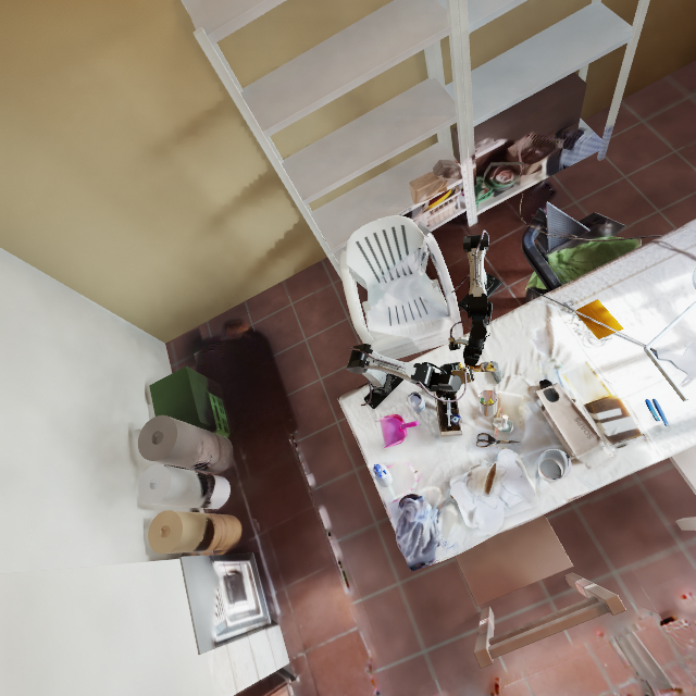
**In this picture, how far from the camera is the white plastic chair at x=371, y=259? A rough figure will do.**
2.4 metres

**Quick one: depth of the crumpled rag at x=409, y=537? A rough figure will do.**
1.8 metres

**Guess how far point x=219, y=271 is from the lens. A rough figure will do.**
3.1 metres

